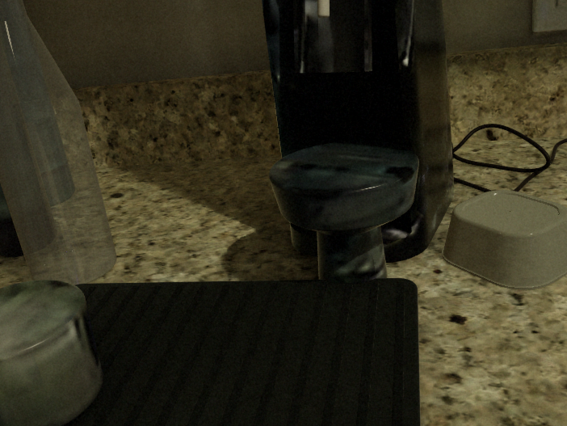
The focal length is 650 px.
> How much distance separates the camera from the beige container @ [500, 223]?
48.0 centimeters.
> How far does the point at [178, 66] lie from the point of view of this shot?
79.1 centimeters.
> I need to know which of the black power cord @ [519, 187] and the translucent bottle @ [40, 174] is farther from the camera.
The black power cord.
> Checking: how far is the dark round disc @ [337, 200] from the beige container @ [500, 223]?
13.9 centimeters.
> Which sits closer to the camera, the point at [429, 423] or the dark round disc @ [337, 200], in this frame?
The point at [429, 423].
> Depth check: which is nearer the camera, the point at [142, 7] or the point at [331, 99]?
The point at [331, 99].
